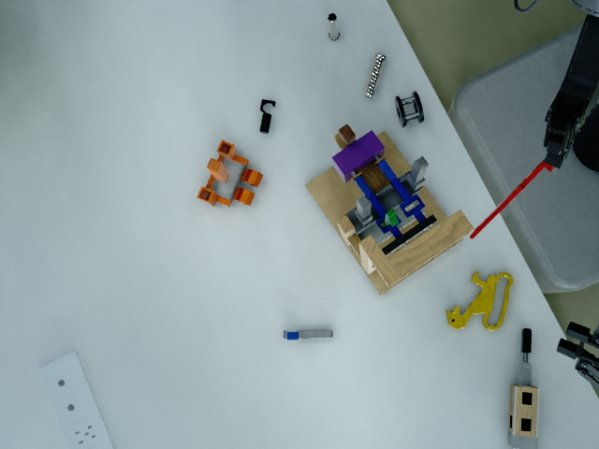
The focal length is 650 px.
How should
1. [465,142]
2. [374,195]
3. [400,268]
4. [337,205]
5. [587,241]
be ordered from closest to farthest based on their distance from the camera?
[400,268], [374,195], [337,205], [587,241], [465,142]

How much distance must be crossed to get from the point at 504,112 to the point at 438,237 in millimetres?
876

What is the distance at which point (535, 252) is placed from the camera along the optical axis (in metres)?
1.287

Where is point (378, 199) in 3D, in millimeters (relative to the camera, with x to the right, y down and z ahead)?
(84, -26, 697)

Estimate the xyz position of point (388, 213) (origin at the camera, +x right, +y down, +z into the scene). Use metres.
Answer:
(0.085, -0.010, 0.623)

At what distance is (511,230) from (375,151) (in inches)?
30.04

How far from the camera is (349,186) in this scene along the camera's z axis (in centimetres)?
83.3

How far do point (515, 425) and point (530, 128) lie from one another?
72.9cm

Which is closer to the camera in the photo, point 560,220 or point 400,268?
point 400,268

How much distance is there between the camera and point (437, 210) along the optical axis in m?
0.818

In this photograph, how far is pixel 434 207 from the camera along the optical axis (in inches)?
32.23

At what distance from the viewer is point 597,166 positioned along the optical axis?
126.2 cm

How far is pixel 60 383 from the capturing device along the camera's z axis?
850mm

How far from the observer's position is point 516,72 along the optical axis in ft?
4.365

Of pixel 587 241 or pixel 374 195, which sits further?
pixel 587 241

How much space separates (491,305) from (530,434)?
15.4 centimetres

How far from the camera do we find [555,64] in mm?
1325

